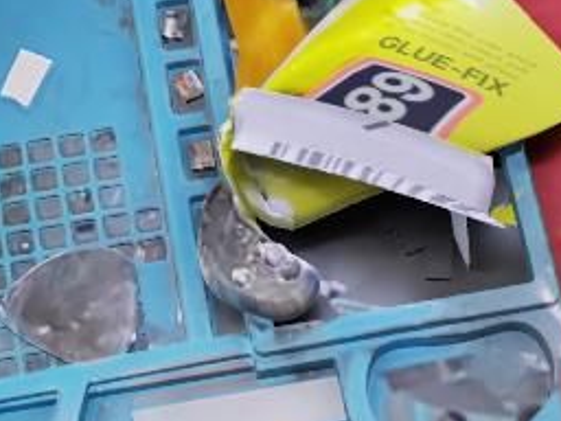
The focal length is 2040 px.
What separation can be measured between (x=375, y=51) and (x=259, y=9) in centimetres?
3.9

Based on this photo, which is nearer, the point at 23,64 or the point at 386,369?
the point at 386,369

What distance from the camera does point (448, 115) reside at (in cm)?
48.9

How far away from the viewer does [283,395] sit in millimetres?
479

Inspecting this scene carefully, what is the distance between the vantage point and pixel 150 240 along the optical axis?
1.638ft

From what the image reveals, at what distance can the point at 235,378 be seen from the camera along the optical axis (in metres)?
0.483

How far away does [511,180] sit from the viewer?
0.495 m

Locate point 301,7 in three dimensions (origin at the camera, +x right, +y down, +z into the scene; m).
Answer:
(0.005, -0.052, 0.522)

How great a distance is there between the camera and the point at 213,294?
0.492 m

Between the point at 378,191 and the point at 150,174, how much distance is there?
6.0 cm

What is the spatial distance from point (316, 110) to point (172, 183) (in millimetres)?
44

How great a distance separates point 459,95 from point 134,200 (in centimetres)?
8.4

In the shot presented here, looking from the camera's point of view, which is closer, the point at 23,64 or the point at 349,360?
the point at 349,360

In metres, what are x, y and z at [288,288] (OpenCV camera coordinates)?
(0.002, 0.018, 0.477)

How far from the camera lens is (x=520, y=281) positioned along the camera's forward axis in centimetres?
48.8

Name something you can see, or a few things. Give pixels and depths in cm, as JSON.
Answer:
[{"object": "yellow glue packaging", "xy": [426, 60], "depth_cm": 49.5}, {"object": "printed packet", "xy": [419, 156], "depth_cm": 47.9}, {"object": "grey pry pick", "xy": [58, 316], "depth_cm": 48.9}]

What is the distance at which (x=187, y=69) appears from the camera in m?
0.519

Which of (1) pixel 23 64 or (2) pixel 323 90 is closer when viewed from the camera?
(2) pixel 323 90
